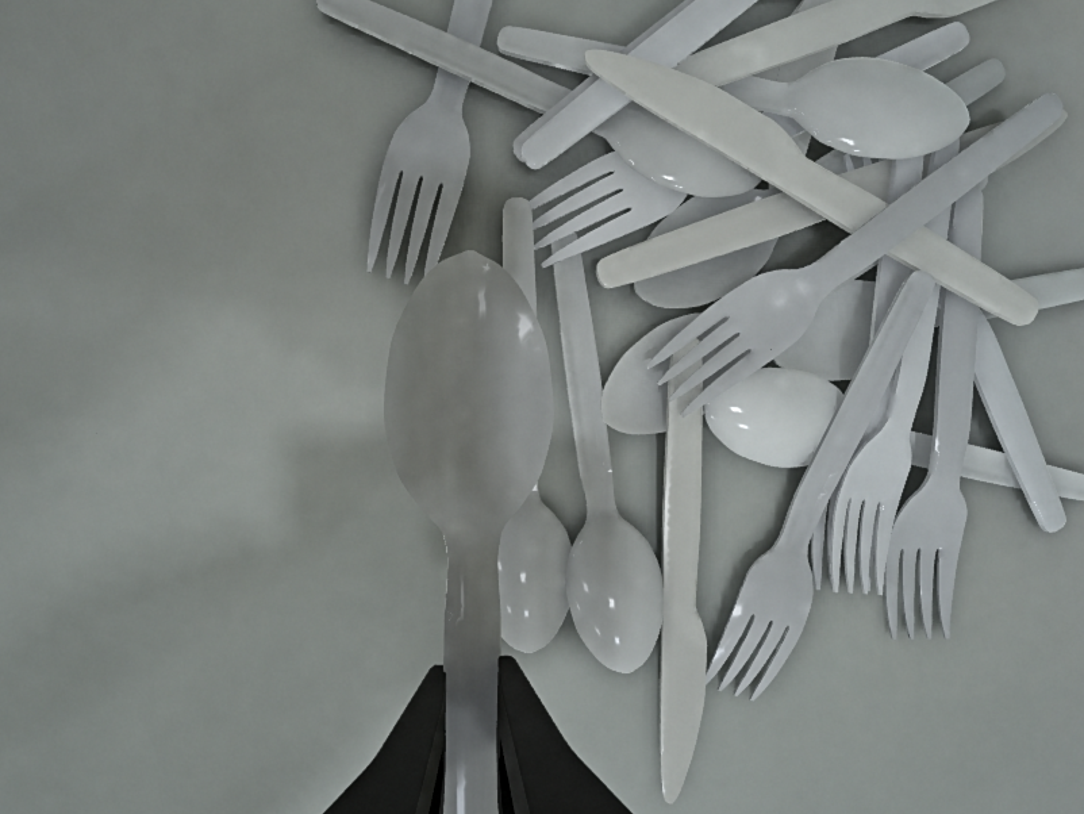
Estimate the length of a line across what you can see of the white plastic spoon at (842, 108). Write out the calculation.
True span: about 2.9 cm
Edges: (838, 149), (849, 58)
Span in pixels = sqrt((849 - 838)^2 + (149 - 58)^2) = 92 px
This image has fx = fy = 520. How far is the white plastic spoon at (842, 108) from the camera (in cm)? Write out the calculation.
Distance from the camera = focal length * true span / span in pixels = 520 * 2.9 / 92 = 16.4 cm
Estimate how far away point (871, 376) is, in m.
0.169
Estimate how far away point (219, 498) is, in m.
0.175
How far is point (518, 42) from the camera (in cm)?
16.8
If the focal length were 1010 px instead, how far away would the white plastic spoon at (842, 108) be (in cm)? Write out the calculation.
Distance from the camera = focal length * true span / span in pixels = 1010 * 2.9 / 92 = 31.8 cm
